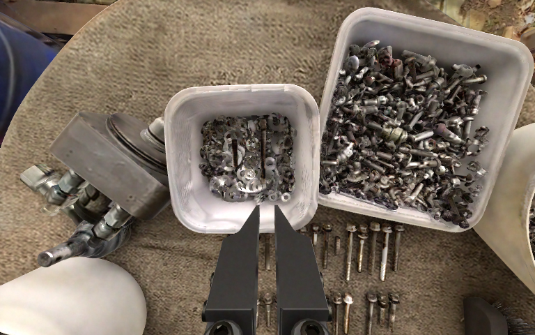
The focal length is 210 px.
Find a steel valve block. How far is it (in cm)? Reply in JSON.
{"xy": [121, 192], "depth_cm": 14.1}
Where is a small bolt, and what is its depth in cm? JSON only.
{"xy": [416, 138], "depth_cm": 17.2}
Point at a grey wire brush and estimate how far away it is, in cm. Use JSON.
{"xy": [475, 310], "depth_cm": 20.8}
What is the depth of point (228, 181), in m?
0.189
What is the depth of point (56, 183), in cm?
18.8
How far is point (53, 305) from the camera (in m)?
0.147
